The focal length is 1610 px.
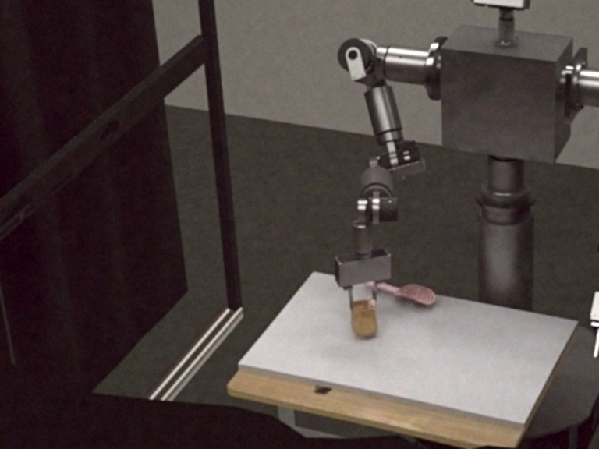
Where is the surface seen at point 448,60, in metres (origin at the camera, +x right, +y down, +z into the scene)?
(0.394, -0.435, 4.274)

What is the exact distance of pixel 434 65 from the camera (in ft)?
14.201

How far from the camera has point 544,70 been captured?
13.690 feet

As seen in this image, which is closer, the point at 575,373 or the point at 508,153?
the point at 508,153

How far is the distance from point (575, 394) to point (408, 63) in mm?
1108

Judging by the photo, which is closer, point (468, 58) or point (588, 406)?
point (468, 58)

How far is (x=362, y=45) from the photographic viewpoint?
438.7 cm

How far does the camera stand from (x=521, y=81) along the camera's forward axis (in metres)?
4.216

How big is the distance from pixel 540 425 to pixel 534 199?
649mm

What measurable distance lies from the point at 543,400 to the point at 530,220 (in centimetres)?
55.7

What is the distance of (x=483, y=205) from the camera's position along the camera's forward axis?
14.624ft

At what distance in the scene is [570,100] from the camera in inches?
164.76

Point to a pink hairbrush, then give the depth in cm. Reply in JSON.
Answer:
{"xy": [415, 291], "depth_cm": 456.1}

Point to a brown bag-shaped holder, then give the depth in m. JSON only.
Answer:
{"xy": [366, 308], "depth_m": 4.457}

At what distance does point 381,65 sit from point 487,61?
1.058ft

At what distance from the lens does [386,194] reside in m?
4.313

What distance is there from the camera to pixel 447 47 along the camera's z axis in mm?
4263

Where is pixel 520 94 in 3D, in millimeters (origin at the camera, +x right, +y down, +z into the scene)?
(581, -341, 4236)
